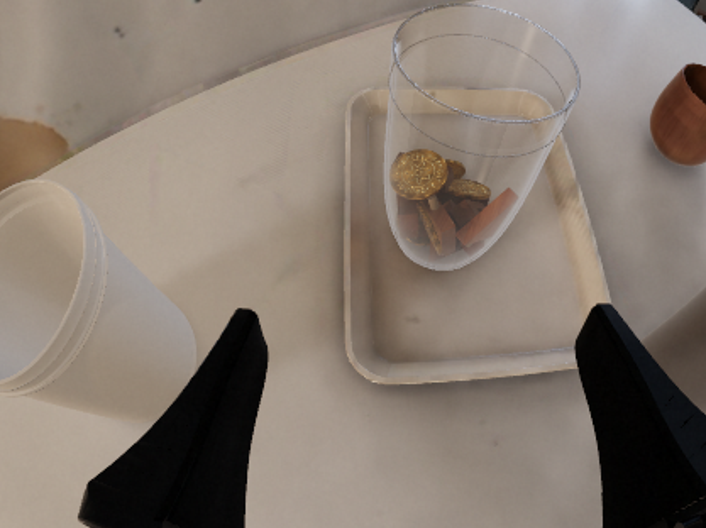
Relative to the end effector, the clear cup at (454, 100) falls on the right.
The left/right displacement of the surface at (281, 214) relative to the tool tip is 9.1 centimetres to the left.
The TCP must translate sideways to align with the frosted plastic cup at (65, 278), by 21.2 centimetres to the left.
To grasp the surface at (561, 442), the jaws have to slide right.
